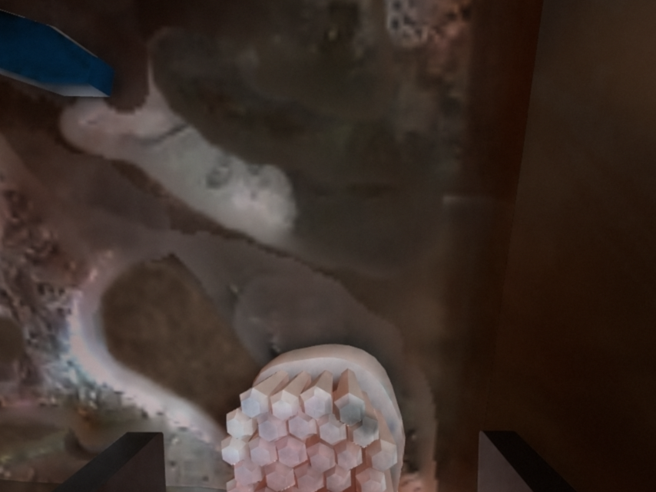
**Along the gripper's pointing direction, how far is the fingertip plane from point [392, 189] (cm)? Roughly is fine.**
2 cm

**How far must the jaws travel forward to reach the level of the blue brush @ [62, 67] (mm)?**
8 mm

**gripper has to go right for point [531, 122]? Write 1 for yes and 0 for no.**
1

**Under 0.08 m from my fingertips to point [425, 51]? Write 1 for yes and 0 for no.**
0

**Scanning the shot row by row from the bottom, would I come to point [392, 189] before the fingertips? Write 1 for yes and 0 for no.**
0

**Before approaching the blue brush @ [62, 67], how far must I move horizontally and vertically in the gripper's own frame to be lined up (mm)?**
Left: 73 mm / up: 105 mm

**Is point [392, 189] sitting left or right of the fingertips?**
Right

